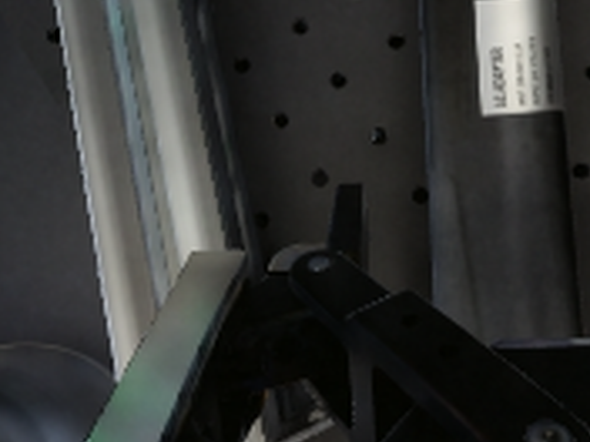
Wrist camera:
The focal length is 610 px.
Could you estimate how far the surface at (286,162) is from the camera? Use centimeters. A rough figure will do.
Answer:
22 cm, roughly.
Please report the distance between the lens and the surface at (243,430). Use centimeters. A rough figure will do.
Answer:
Around 12 cm.
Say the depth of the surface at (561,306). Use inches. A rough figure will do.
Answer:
It's 7 in away.
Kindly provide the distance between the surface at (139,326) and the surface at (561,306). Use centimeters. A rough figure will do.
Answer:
About 12 cm, straight-line.
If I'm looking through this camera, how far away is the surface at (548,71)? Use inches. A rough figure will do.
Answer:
Somewhere near 7 in.
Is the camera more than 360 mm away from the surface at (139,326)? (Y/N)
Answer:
N
